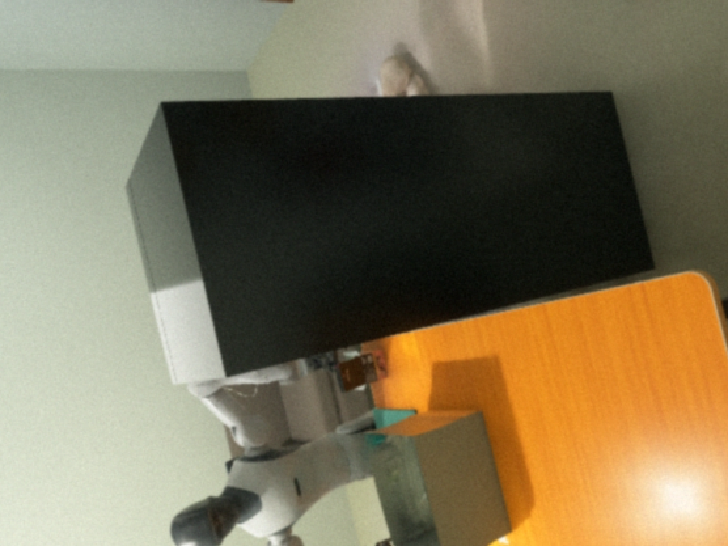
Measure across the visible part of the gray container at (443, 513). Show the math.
Physical span ≈ 42.1 cm
Opposite edges: (379, 502), (497, 473)
Span in pixels = √((497 − 379)² + (502 − 473)²) = 122 px
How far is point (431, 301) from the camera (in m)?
1.650
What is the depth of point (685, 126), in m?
1.947
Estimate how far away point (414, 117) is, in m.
1.700
